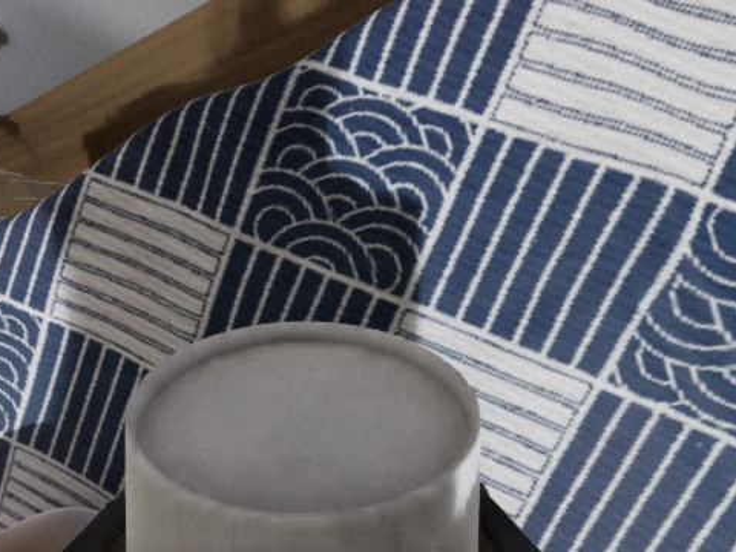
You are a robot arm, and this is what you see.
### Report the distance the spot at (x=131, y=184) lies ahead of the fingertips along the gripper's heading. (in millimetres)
about 135 mm

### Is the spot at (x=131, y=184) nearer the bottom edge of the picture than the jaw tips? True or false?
false

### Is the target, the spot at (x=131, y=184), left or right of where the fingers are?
left

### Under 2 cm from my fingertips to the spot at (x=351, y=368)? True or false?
false

